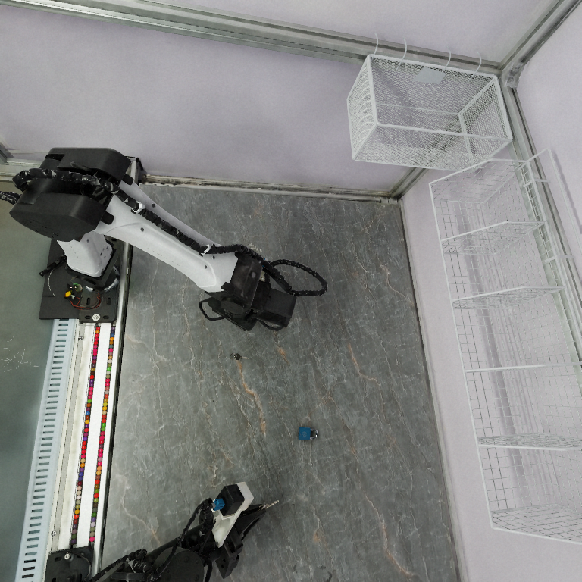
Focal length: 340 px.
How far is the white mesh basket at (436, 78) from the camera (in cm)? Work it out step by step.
Physical size ≈ 28.9 cm
Edge pixels: (348, 95), (506, 111)
Apparent size = √((506 − 348)² + (111 − 95)²) = 159 px
Depth = focal length × physical size / apparent size = 340 × 28.9 / 159 = 61.8 cm
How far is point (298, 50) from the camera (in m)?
0.563
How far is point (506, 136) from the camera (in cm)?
61.5
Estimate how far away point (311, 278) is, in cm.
85.1
